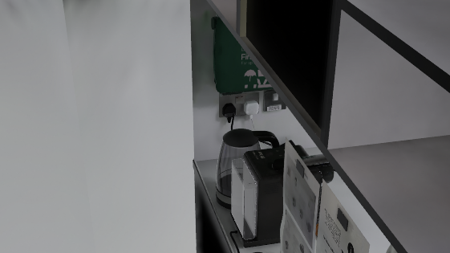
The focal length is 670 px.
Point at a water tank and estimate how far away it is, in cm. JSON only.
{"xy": [241, 192], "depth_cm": 199.2}
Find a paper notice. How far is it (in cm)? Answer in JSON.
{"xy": [306, 197], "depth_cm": 127.4}
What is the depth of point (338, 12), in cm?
100.9
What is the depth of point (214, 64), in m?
2.219
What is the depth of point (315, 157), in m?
1.978
